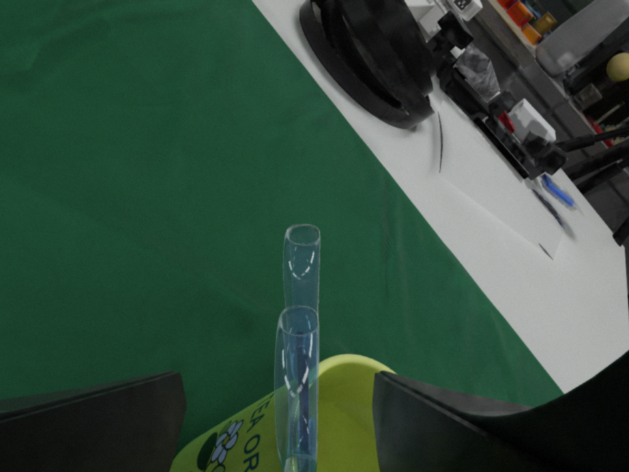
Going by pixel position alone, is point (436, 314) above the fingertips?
Yes.
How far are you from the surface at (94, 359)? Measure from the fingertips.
5.8 inches away.
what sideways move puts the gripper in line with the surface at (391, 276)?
It's 2.8 inches right.
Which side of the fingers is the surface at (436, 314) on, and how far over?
4.5 inches right.
